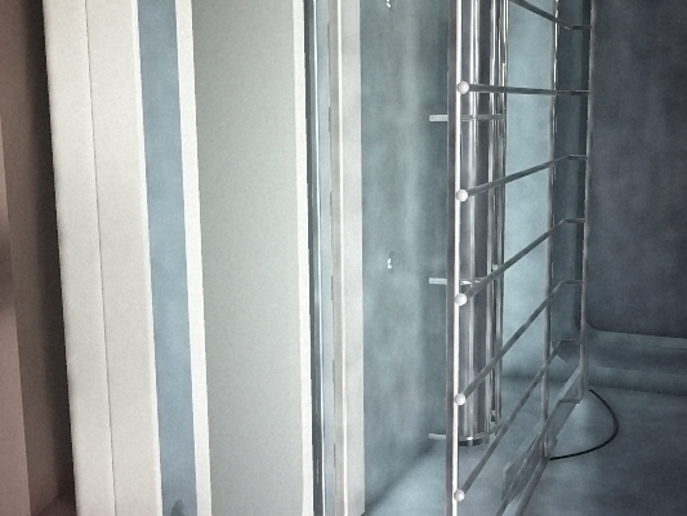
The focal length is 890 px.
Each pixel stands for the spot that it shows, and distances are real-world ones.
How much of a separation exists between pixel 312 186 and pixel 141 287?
13.9 cm

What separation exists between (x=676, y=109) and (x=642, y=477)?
18.7 cm

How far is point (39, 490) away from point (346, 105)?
6.92 inches

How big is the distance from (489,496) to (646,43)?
0.776ft

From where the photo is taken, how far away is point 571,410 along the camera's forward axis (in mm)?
394

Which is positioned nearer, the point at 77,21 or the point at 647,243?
the point at 77,21

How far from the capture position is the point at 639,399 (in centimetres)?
41.1

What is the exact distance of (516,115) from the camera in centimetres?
42.6

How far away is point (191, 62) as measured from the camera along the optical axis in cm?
13.4

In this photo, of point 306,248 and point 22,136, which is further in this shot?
point 306,248

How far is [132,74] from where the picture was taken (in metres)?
0.10

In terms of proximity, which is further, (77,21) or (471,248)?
(471,248)

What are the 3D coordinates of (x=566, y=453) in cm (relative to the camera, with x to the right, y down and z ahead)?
(8.7, 7.6, 34.8)

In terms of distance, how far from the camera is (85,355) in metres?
0.10

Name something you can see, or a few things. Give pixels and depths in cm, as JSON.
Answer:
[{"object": "oven wire rack", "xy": [455, 169], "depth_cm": 19.6}]

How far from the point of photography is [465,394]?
0.675 ft

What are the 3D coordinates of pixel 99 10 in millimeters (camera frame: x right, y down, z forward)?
(-26, -27, 97)

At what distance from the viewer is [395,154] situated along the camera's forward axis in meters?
0.31
